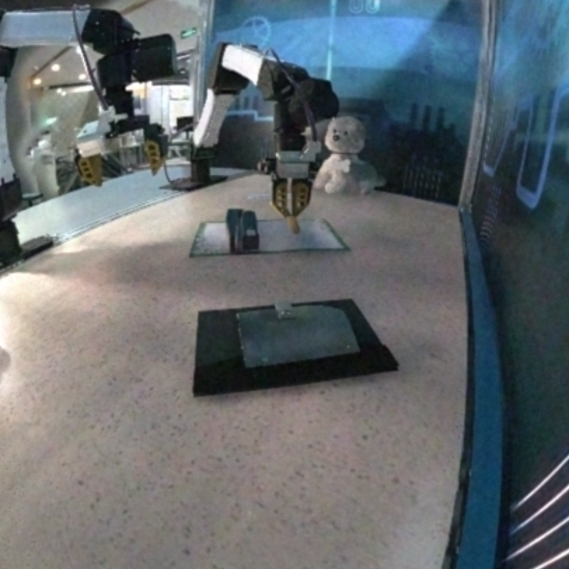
From the look of it, pixel [330, 184] is 83 cm from the camera.
The camera's distance to the white sheet near [271, 237] comes out to 54 cm.
Going straight from the white sheet near [271, 237] to pixel [545, 128] covers 44 cm.
